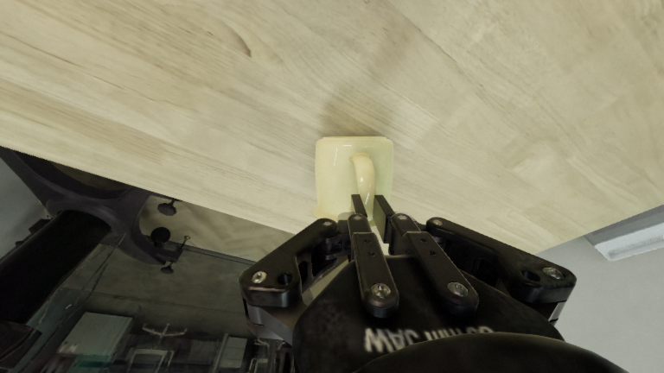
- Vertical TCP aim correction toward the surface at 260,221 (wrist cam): Down
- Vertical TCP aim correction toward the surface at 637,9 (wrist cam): Up
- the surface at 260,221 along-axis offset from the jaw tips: 0.198m
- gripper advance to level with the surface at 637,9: 0.069m
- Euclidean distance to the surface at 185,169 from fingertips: 0.284m
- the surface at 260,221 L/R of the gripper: Left
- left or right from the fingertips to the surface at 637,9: Right
